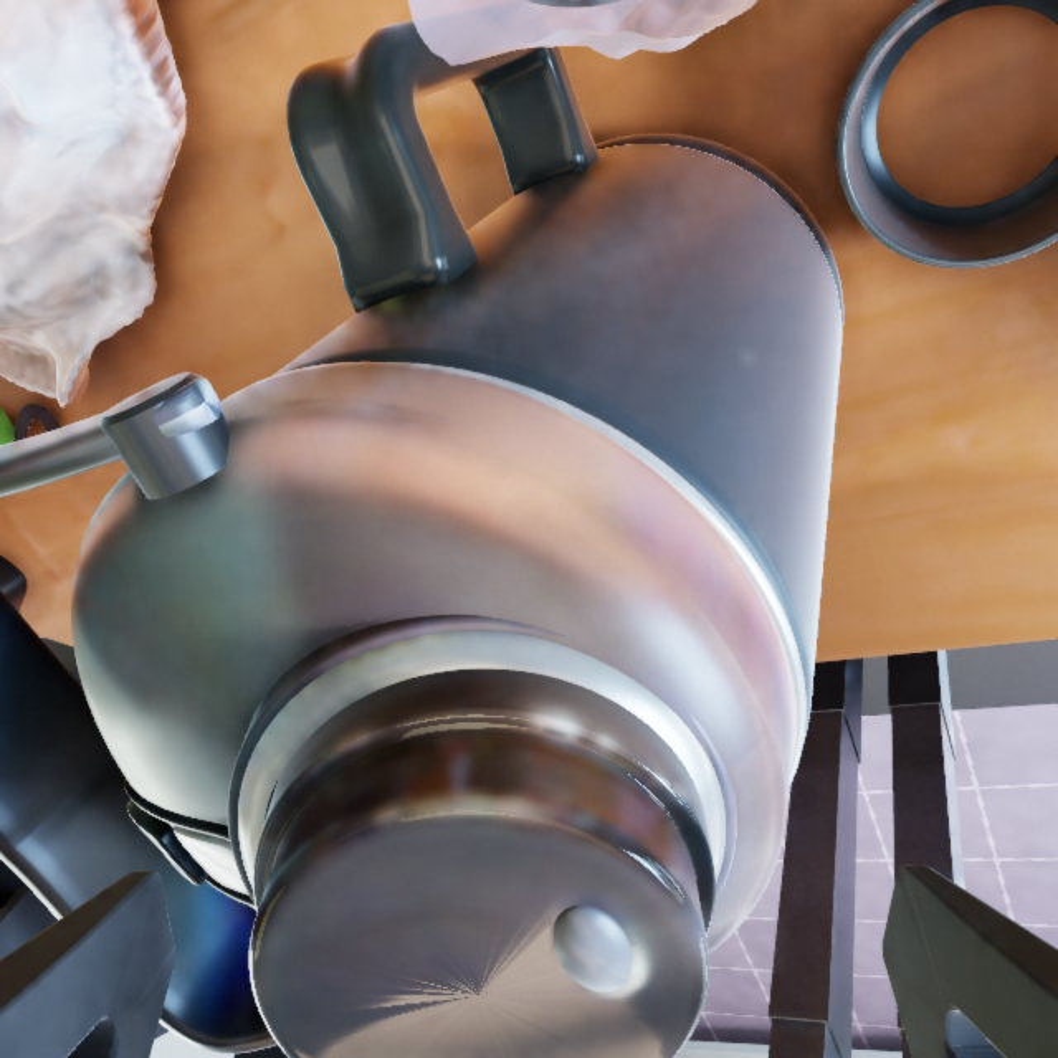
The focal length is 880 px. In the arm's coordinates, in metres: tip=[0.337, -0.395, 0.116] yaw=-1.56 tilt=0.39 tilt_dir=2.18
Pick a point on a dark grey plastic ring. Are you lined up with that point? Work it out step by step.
Dark grey plastic ring: pixel (893, 209)
Going straight down, the gripper lands at: (577, 776)
Offset right in the image ≈ 0.039 m
Offset up in the image ≈ 0.023 m
Image right, in the arm's axes = (cos(yaw), sin(yaw)) = (cos(-1.56), sin(-1.56)) = (0.011, -1.000)
Image up, in the arm's axes = (-sin(yaw), cos(yaw)) = (1.000, 0.011)
Move = offset right × image right + offset up × image up = 0.039 × (0.011, -1.000) + 0.023 × (1.000, 0.011) = (0.023, -0.039) m
Goal = tip + move = (0.337, -0.395) + (0.023, -0.039) = (0.360, -0.434) m
Distance to move = √(0.023² + (-0.039)²) = 0.045 m
Lined up (within 0.02 m)? 0.045 ≥ 0.02, so no
